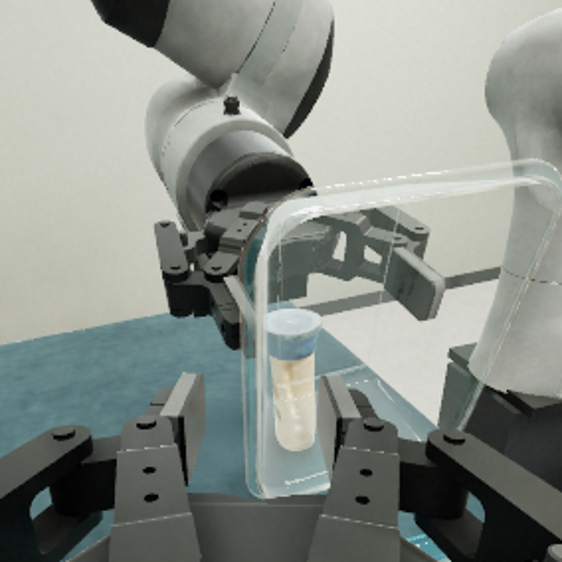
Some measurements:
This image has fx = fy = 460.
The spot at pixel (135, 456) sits 3 in from the camera.
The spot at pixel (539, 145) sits 21 in from the camera.
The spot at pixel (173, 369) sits 27 in from the camera.
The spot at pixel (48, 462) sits 4 in from the camera.
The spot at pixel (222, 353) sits 29 in from the camera.
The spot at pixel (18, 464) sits 3 in from the camera.
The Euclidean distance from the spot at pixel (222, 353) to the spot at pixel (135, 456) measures 26 in.
